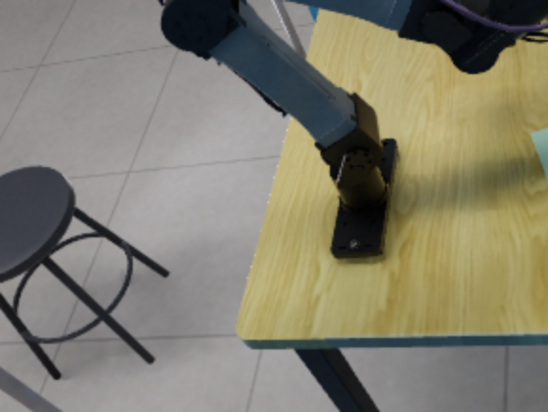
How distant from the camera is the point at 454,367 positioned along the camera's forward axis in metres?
1.688

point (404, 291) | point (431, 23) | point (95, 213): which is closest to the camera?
point (431, 23)

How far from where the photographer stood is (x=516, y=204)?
0.985 m

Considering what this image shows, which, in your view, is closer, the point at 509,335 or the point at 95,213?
the point at 509,335

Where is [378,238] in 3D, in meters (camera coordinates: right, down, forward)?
(0.136, 0.042, 1.012)

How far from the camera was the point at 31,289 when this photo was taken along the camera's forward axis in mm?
2375

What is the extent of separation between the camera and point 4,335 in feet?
7.532

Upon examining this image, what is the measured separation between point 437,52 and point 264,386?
3.130 ft

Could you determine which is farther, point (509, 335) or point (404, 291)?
point (404, 291)

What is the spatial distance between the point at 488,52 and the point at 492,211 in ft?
0.743

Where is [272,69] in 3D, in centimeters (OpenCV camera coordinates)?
(0.0, -15.0, 88.7)

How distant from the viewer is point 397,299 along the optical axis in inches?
37.97

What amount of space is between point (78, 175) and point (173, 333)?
2.611ft

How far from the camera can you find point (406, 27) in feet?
2.730

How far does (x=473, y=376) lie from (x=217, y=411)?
61.0 centimetres

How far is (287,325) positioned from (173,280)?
121.6 centimetres

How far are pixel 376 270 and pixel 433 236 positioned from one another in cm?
8.7

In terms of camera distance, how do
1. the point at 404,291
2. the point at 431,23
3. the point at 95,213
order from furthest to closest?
the point at 95,213 → the point at 404,291 → the point at 431,23

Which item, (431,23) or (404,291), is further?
(404,291)

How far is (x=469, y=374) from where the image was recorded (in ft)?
5.452

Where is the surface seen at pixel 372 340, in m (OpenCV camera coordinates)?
(0.120, 0.165, 0.948)

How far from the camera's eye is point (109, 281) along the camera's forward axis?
2.275 metres

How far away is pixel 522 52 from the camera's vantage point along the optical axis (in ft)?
3.802
